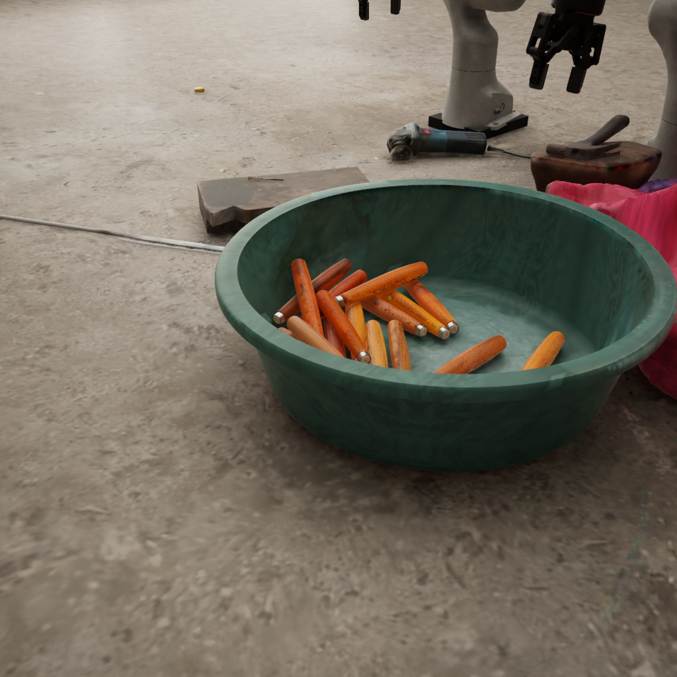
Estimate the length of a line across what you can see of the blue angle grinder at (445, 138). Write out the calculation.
Real size: about 24.2 cm
Opposite edges: (386, 143), (485, 135)
Apparent size = sqrt((485 - 386)^2 + (143 - 135)^2) = 99 px
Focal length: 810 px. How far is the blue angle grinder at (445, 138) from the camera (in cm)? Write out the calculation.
Depth = focal length * real size / apparent size = 810 * 24.2 / 99 = 198.0 cm
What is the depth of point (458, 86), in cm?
202.6
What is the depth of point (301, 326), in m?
1.148
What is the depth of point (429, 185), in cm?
133.5
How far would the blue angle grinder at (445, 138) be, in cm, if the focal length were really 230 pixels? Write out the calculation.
Depth = focal length * real size / apparent size = 230 * 24.2 / 99 = 56.2 cm
